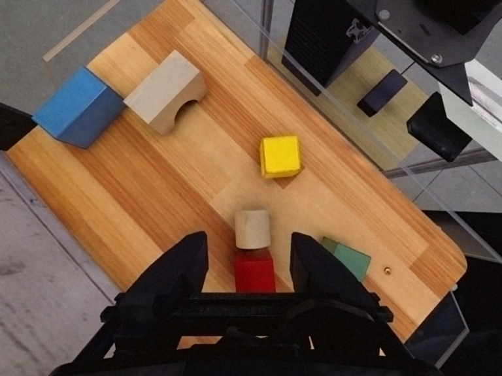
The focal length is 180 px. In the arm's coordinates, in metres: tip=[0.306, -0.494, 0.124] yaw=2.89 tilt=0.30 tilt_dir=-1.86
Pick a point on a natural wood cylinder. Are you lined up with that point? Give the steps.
Natural wood cylinder: at (255, 235)
Where the gripper would land: (248, 239)
Gap right in the picture ≈ 0.006 m
Gap up in the picture ≈ 0.002 m
Picture right, in the arm's axes = (cos(yaw), sin(yaw)) = (cos(2.89), sin(2.89)) = (-0.969, 0.249)
Picture up, in the arm's axes = (-sin(yaw), cos(yaw)) = (-0.249, -0.969)
Move = gap right · picture right + gap up · picture up = 0.006 · (-0.969, 0.249) + 0.002 · (-0.249, -0.969) = (-0.006, 0.000) m
New position = tip + move = (0.306, -0.494) + (-0.006, 0.000) = (0.300, -0.494) m
Distance to move = √((-0.006)² + 0.000²) = 0.006 m
Lined up (within 0.02 m)? 0.006 < 0.02, so yes
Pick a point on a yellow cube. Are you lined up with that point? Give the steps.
Yellow cube: at (285, 153)
Where the gripper would land: (248, 239)
Gap right in the picture ≈ 0.029 m
Gap up in the picture ≈ 0.067 m
Picture right, in the arm's axes = (cos(yaw), sin(yaw)) = (cos(2.89), sin(2.89)) = (-0.969, 0.249)
Picture up, in the arm's axes = (-sin(yaw), cos(yaw)) = (-0.249, -0.969)
Move = gap right · picture right + gap up · picture up = 0.029 · (-0.969, 0.249) + 0.067 · (-0.249, -0.969) = (-0.045, -0.058) m
New position = tip + move = (0.306, -0.494) + (-0.045, -0.058) = (0.261, -0.552) m
Distance to move = √((-0.045)² + (-0.058)²) = 0.073 m
Lined up (within 0.02 m)? 0.073 ≥ 0.02, so no
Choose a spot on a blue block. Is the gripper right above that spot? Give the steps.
Blue block: at (87, 111)
Where the gripper would land: (248, 239)
Gap right in the picture ≈ -0.134 m
Gap up in the picture ≈ 0.104 m
Picture right, in the arm's axes = (cos(yaw), sin(yaw)) = (cos(2.89), sin(2.89)) = (-0.969, 0.249)
Picture up, in the arm's axes = (-sin(yaw), cos(yaw)) = (-0.249, -0.969)
Move = gap right · picture right + gap up · picture up = -0.134 · (-0.969, 0.249) + 0.104 · (-0.249, -0.969) = (0.104, -0.134) m
New position = tip + move = (0.306, -0.494) + (0.104, -0.134) = (0.410, -0.628) m
Distance to move = √(0.104² + (-0.134)²) = 0.170 m
Lined up (within 0.02 m)? 0.170 ≥ 0.02, so no
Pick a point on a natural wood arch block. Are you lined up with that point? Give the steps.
Natural wood arch block: at (166, 98)
Where the gripper would land: (248, 239)
Gap right in the picture ≈ -0.067 m
Gap up in the picture ≈ 0.114 m
Picture right, in the arm's axes = (cos(yaw), sin(yaw)) = (cos(2.89), sin(2.89)) = (-0.969, 0.249)
Picture up, in the arm's axes = (-sin(yaw), cos(yaw)) = (-0.249, -0.969)
Move = gap right · picture right + gap up · picture up = -0.067 · (-0.969, 0.249) + 0.114 · (-0.249, -0.969) = (0.037, -0.127) m
New position = tip + move = (0.306, -0.494) + (0.037, -0.127) = (0.343, -0.621) m
Distance to move = √(0.037² + (-0.127)²) = 0.132 m
Lined up (within 0.02 m)? 0.132 ≥ 0.02, so no
